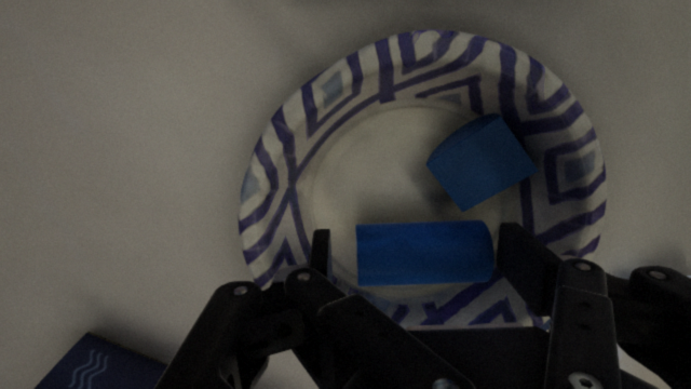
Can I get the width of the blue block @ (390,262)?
0.028 m
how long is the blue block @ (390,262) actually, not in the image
0.060 m
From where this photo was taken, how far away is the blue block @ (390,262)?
0.161 m
